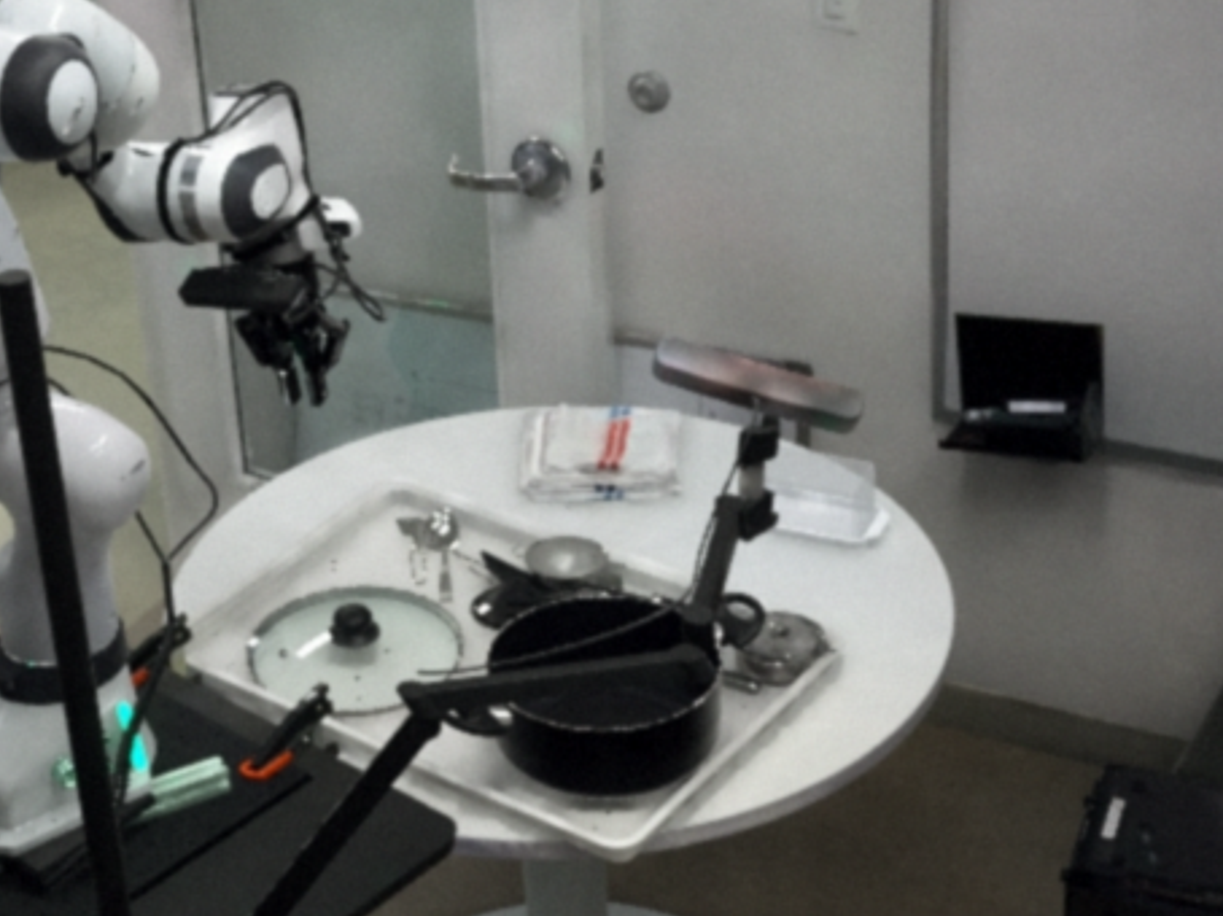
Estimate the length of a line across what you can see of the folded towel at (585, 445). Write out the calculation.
Actual size ≈ 17.2 cm
Edge pixels: (525, 445), (662, 445)
Size in the image = 662 - 525 = 137 px
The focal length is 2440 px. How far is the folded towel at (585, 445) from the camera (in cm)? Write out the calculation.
Depth = focal length * actual size / size in the image = 2440 * 17.2 / 137 = 306.3 cm
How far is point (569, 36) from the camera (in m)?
3.211
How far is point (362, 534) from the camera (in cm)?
299.8
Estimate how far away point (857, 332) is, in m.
3.515
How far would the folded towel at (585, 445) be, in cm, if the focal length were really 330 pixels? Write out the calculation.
Depth = focal length * actual size / size in the image = 330 * 17.2 / 137 = 41.4 cm
